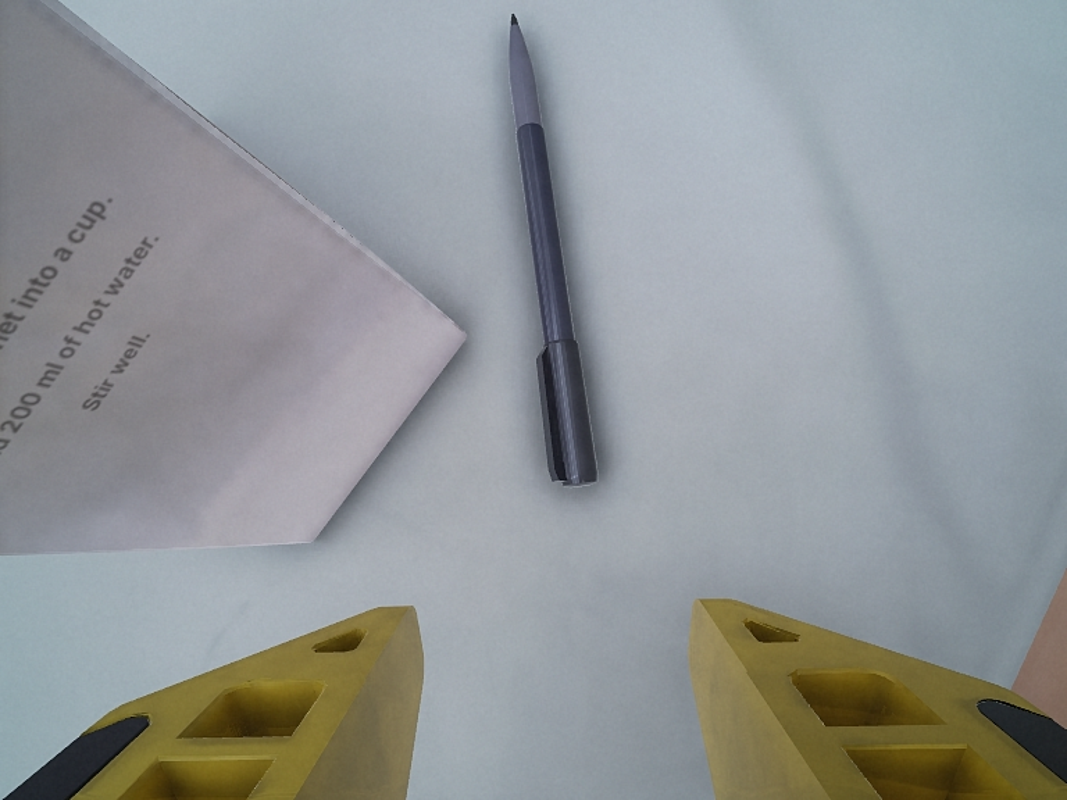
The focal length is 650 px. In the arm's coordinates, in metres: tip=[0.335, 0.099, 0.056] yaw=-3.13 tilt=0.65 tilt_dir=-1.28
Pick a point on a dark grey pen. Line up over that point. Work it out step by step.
Dark grey pen: at (567, 452)
Spot straight below the gripper: (617, 562)
Offset right in the picture ≈ -0.011 m
Offset up in the picture ≈ 0.029 m
Picture right, in the arm's axes = (cos(yaw), sin(yaw)) = (cos(-3.13), sin(-3.13)) = (-1.000, -0.012)
Picture up, in the arm's axes = (-sin(yaw), cos(yaw)) = (0.012, -1.000)
Move = offset right * picture right + offset up * picture up = -0.011 * (-1.000, -0.012) + 0.029 * (0.012, -1.000) = (0.011, -0.029) m
Goal = tip + move = (0.335, 0.099) + (0.011, -0.029) = (0.346, 0.070) m
Distance to move = sqrt(0.011^2 + (-0.029)^2) = 0.031 m
Lined up before moving (within 0.02 m)? 0.031 >= 0.02, so no
